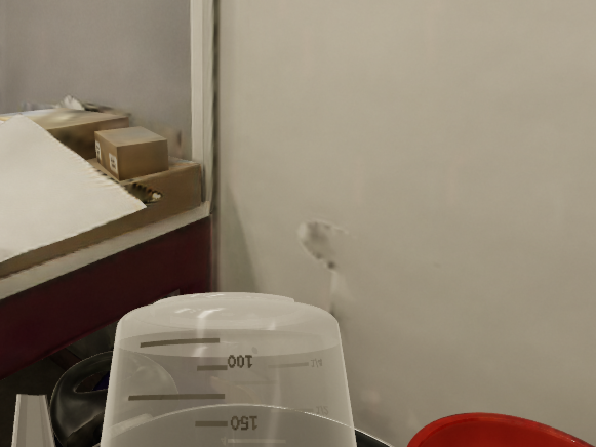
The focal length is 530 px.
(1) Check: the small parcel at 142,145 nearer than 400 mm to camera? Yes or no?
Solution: No.
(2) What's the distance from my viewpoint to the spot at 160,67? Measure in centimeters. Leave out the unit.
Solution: 91.9
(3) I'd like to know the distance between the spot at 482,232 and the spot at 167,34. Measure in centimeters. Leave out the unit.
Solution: 59.3
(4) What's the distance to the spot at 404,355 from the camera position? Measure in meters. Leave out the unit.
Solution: 0.871
